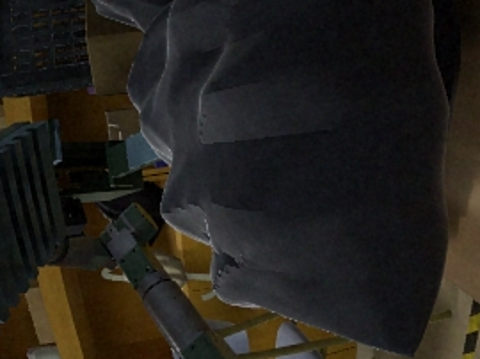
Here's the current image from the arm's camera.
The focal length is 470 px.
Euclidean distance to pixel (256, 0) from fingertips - 0.06 m
